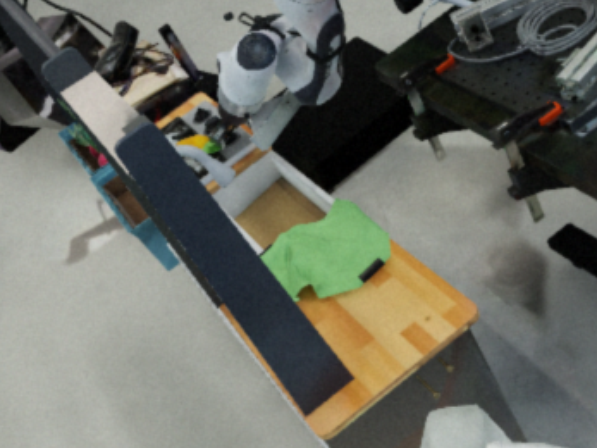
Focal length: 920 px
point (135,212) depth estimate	1.71 metres
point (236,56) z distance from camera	1.61 metres
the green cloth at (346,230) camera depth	1.56 metres
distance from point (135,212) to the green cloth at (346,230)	0.42 metres
